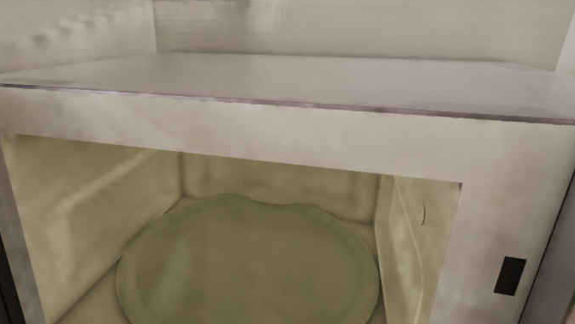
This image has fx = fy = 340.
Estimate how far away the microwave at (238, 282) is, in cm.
36.7
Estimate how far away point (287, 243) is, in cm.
44.2
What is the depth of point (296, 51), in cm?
49.5
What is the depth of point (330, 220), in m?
0.488
